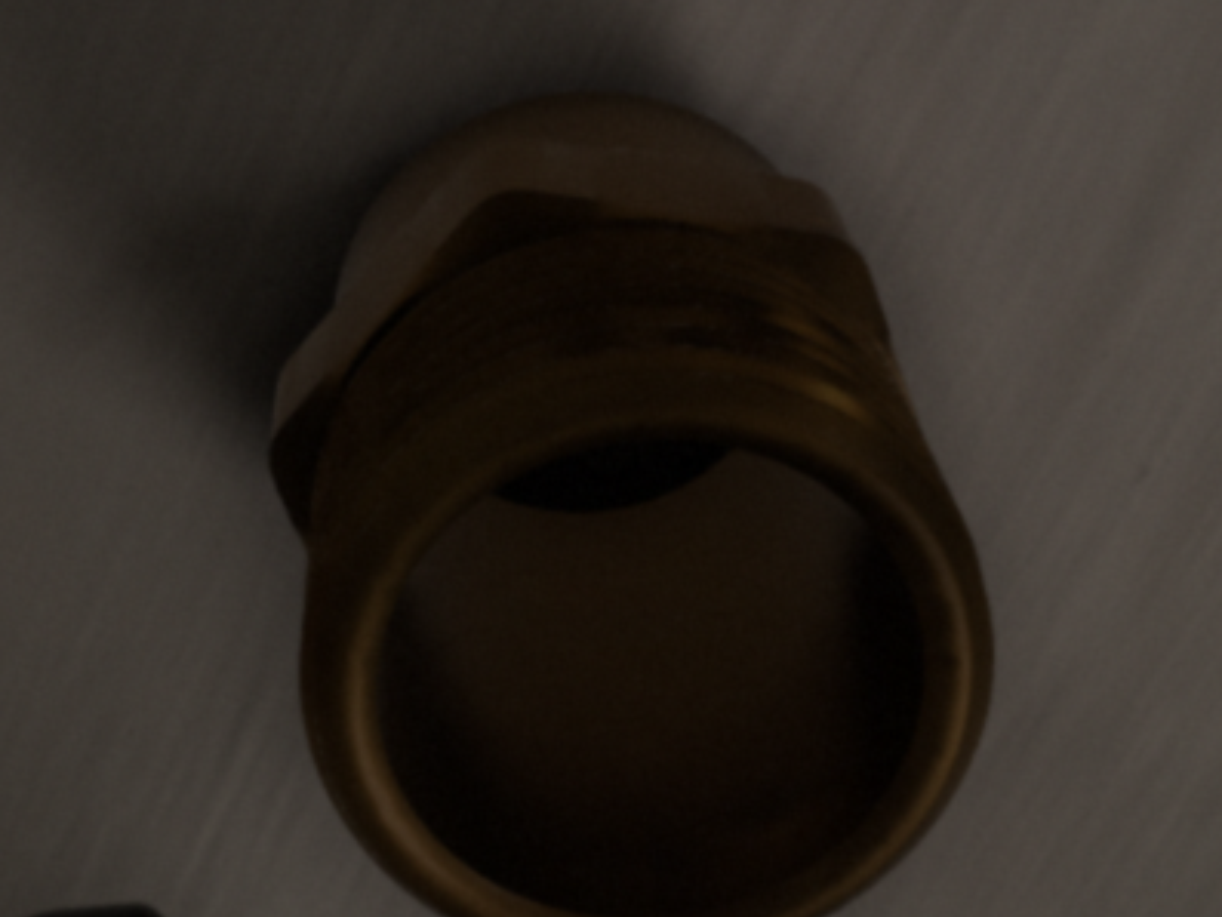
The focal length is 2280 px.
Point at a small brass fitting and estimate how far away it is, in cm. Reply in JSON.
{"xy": [764, 620], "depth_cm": 9.7}
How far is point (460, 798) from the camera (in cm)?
8.5
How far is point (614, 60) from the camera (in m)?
0.105
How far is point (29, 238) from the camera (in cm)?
10.6
